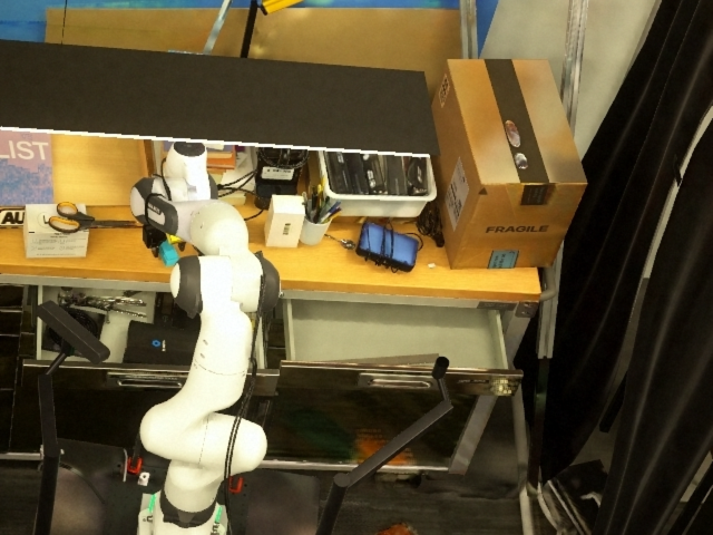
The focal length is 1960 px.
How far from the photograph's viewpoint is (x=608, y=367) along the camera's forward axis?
5.12 m

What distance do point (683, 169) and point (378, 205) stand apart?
138.8 cm

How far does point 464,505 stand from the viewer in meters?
5.38

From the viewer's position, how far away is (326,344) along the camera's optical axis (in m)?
4.62

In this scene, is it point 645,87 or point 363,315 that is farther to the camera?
point 645,87

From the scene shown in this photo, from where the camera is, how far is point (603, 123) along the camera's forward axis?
17.135 feet

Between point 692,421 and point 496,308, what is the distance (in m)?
0.63

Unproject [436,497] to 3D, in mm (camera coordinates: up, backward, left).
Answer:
(-630, -5377, -218)

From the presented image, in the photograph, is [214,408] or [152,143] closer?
[214,408]

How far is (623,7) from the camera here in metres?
5.09

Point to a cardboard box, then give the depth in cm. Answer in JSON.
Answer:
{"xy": [530, 204], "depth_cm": 447.6}

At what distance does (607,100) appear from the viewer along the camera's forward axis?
5.37 m

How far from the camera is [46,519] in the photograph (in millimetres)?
3967

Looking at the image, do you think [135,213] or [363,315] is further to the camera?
[363,315]

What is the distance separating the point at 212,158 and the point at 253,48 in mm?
596

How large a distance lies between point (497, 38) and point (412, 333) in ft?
3.01

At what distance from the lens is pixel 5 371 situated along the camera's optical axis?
15.464 feet

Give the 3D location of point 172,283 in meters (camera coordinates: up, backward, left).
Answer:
(-0.032, -3.837, 0.360)

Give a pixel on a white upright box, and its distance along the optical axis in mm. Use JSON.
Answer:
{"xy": [289, 221], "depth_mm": 4498}

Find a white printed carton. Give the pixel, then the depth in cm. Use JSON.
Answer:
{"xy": [60, 245], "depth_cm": 439.7}
